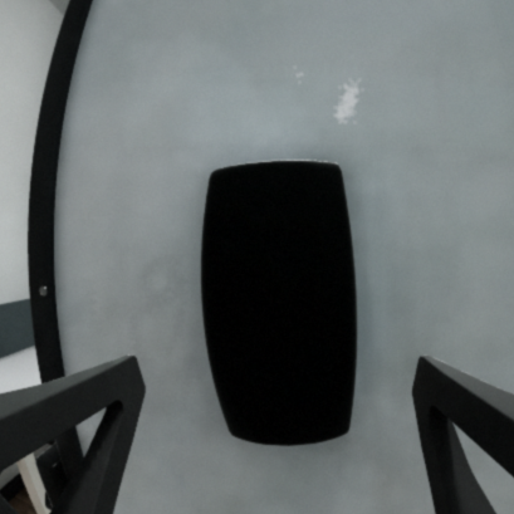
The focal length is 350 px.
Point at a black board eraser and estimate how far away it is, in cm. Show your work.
Position in the image: (253, 337)
Edges: (201, 302), (356, 302)
Apparent size = 356 − 201 = 155 px
Physical size ≈ 5.2 cm
Depth = focal length × physical size ÷ apparent size = 350 × 5.2 ÷ 155 = 11.7 cm
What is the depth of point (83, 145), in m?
0.152
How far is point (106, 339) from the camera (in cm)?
15.3
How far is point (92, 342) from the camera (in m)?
0.153
